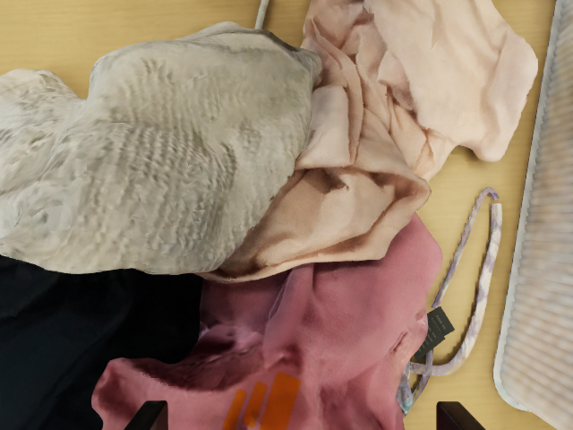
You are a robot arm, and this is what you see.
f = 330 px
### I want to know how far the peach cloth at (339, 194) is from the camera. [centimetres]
16.3

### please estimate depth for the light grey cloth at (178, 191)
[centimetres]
12.8

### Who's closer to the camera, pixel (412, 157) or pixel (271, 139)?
pixel (271, 139)

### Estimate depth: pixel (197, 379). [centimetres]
14.3

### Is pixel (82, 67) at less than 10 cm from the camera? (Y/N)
N

